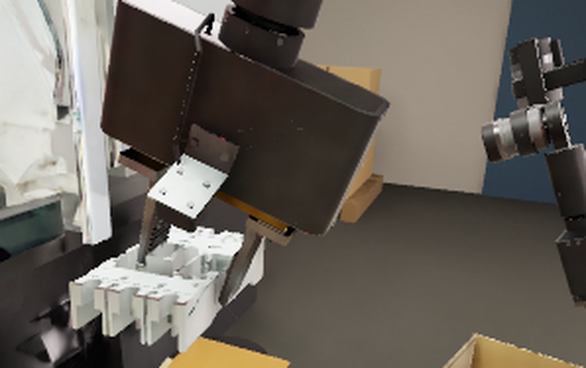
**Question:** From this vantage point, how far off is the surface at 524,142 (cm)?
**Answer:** The z-distance from the camera to the surface at 524,142 is 72.4 cm.

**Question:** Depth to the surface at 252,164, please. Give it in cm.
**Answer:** From where the picture was taken, the surface at 252,164 is about 29.2 cm away.

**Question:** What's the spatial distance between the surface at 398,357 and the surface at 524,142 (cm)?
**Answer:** distance from the surface at 398,357 to the surface at 524,142 is roughly 149.4 cm

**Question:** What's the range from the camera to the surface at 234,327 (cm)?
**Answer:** Seen from the camera, the surface at 234,327 lies at a depth of 221.4 cm.

